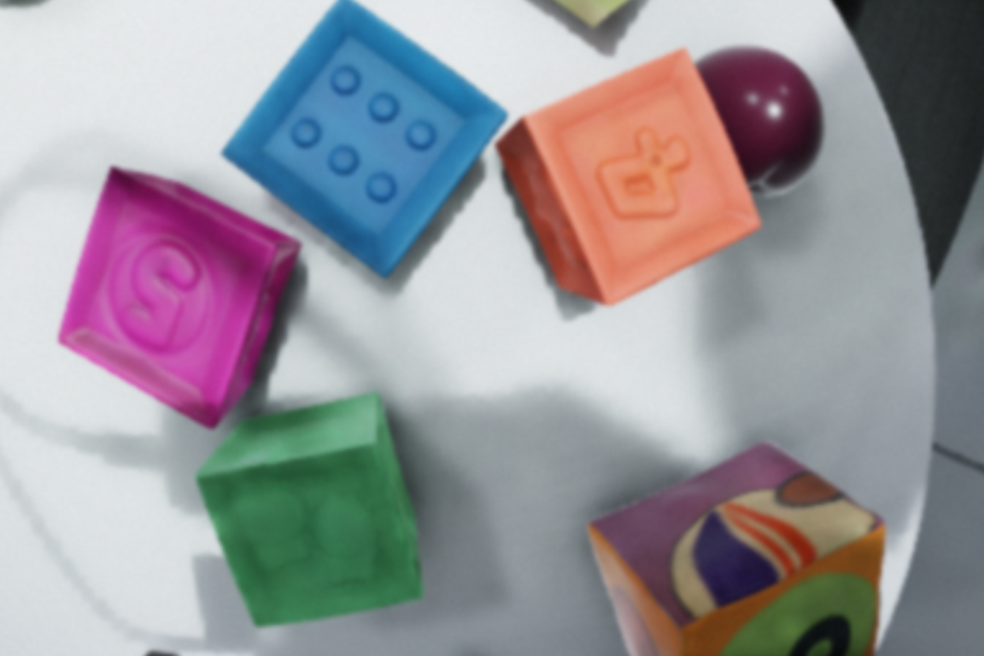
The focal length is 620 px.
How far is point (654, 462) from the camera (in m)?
0.215
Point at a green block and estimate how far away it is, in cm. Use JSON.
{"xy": [280, 503], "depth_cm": 16.2}
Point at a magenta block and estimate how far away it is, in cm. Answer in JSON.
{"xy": [165, 303], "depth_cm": 16.0}
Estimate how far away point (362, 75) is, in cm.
15.8
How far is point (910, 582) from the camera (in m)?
0.634
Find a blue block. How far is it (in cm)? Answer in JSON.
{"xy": [370, 172], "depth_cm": 16.0}
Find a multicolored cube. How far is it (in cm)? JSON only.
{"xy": [741, 600], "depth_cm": 13.8}
